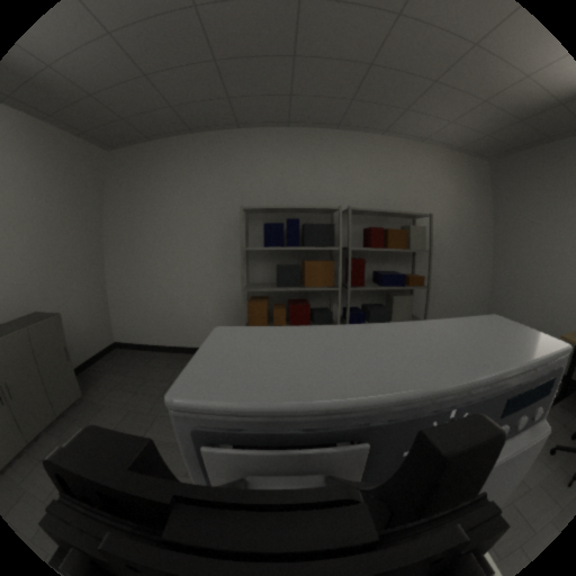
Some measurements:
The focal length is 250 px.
Let me know the depth of point (239, 345).
Answer: 204 mm
From the camera's point of view, which is nearer: point (276, 384) or point (179, 458)?
Answer: point (276, 384)
Farther one, point (437, 335) or point (349, 356)?
Answer: point (437, 335)
